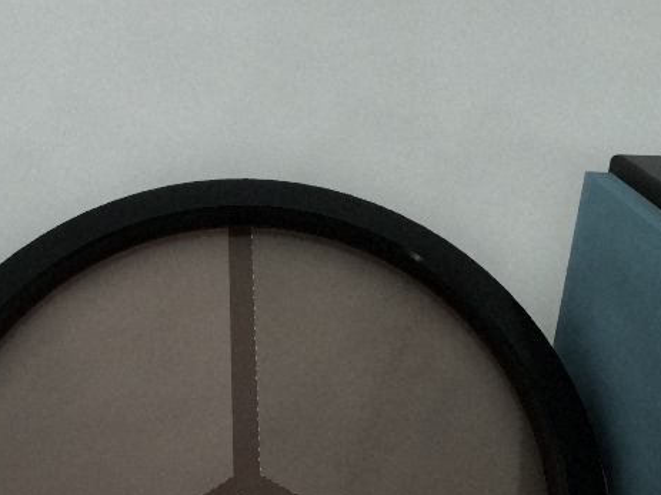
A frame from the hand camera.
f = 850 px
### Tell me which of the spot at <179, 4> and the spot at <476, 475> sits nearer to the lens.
The spot at <476, 475>

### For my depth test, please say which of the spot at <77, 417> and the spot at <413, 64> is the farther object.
The spot at <413, 64>

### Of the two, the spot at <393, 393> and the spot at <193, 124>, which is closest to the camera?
The spot at <393, 393>

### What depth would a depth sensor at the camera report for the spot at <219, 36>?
12.7 cm

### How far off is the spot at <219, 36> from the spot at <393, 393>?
8.1 cm

